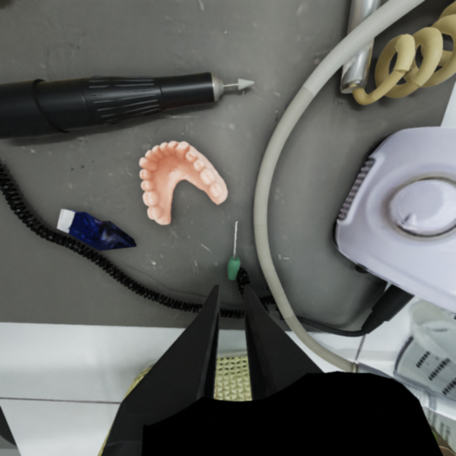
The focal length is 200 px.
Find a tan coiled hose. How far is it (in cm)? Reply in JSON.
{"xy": [406, 44], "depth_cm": 10.4}
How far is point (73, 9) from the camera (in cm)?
12.2
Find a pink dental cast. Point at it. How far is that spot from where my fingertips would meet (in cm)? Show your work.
Where the fingertips would meet: pixel (231, 292), depth ≈ 12.4 cm
Pink dental cast: pixel (183, 166), depth ≈ 14.6 cm
Forward = object depth - fingertip depth = 14.6 - 12.4 = 2.2 cm
Right of the fingertips ≈ -3.5 cm
Down from the fingertips ≈ -8.6 cm
Straight-line distance = √(forward² + right² + down²) = √(2.2² + (-3.5)² + (-8.6)²) = 9.5 cm
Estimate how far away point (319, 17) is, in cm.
12.4
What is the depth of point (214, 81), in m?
0.120
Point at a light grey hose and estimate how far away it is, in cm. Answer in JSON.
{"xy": [271, 158], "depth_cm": 13.7}
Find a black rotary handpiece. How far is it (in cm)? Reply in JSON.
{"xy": [85, 105], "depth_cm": 11.6}
